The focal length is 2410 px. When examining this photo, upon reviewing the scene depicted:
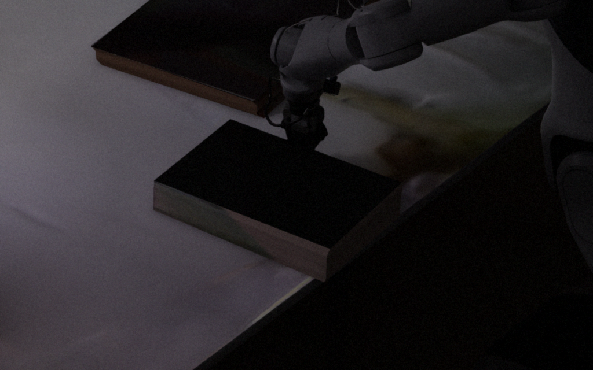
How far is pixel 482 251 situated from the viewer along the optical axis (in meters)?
5.735

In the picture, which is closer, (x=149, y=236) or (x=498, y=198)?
(x=149, y=236)

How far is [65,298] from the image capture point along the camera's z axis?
4247 mm

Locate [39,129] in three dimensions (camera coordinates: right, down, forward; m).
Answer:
(-0.500, -0.108, 4.691)

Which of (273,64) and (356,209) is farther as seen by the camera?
(273,64)

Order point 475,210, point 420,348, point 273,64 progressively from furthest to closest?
1. point 475,210
2. point 420,348
3. point 273,64

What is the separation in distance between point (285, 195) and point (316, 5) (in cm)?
74.1

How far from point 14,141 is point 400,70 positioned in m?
0.810

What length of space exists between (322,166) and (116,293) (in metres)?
0.490

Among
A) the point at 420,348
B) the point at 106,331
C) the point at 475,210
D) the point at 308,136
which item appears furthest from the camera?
the point at 475,210

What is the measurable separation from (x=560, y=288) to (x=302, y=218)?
4.648 feet

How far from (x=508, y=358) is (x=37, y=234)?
44.44 inches

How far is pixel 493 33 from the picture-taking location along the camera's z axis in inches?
198.37

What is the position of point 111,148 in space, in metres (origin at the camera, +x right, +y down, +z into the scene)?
(-0.356, -0.070, 4.642)

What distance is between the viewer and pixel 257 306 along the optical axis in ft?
13.917

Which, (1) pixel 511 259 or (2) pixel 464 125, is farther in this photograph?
(1) pixel 511 259

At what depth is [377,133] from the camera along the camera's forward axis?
471.1 cm

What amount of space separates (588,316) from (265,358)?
77.3 centimetres

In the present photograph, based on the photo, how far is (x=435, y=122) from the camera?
474.9 centimetres

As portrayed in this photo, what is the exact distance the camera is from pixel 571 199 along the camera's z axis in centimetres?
455.5

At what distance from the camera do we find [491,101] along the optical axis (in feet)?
15.807

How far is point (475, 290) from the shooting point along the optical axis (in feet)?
18.395

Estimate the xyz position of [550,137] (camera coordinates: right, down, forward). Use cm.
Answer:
(48.0, -8.9, 456.2)
